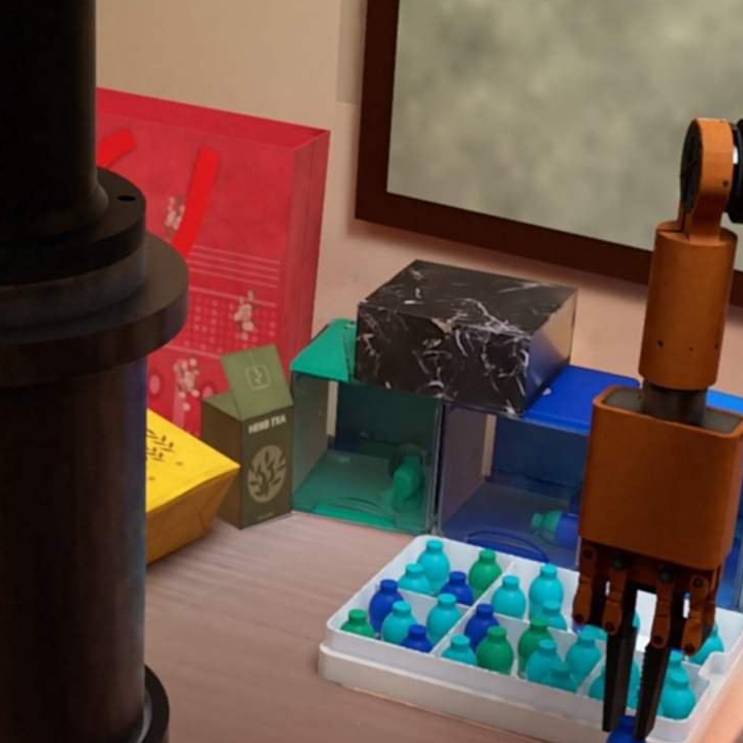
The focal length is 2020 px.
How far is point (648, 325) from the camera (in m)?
1.08
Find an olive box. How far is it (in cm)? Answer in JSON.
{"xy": [257, 447], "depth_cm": 150.5}
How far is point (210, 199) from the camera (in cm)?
154.8
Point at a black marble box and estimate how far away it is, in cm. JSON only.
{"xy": [439, 338], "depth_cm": 146.2}
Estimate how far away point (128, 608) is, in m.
0.75
